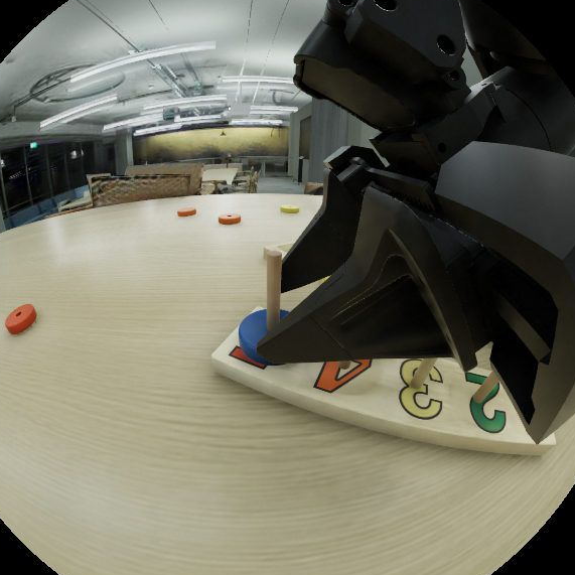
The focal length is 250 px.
true distance pixel (x=471, y=428) to the red ring at (x=23, y=315): 33 centimeters
d(pixel (x=190, y=263), pixel (x=226, y=515)): 23 centimeters
depth of the red ring at (x=23, y=315): 13 centimeters
distance camera to pixel (x=416, y=512): 6 centimeters
shallower of pixel (x=471, y=428) and pixel (x=534, y=317): pixel (x=534, y=317)
camera-to-pixel (x=85, y=252) distance: 27 centimeters
